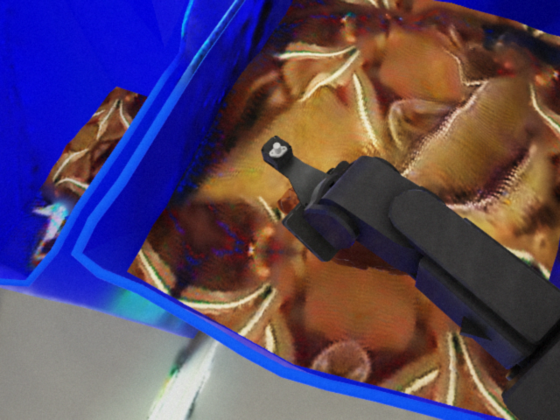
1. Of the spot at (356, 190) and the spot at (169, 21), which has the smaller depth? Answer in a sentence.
Out of the spot at (356, 190) and the spot at (169, 21), closest to the camera is the spot at (356, 190).
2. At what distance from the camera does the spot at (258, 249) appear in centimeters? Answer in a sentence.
The z-distance from the camera to the spot at (258, 249) is 62.9 centimeters.
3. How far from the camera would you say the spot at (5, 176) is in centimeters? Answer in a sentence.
From the lens, the spot at (5, 176) is about 115.1 centimeters away.
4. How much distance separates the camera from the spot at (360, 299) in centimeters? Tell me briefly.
The spot at (360, 299) sits 58.9 centimeters from the camera.
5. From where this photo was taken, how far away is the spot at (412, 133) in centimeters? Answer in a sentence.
In camera coordinates, the spot at (412, 133) has a depth of 66.7 centimeters.
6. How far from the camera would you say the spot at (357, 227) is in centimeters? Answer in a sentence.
The distance from the camera to the spot at (357, 227) is 41.2 centimeters.
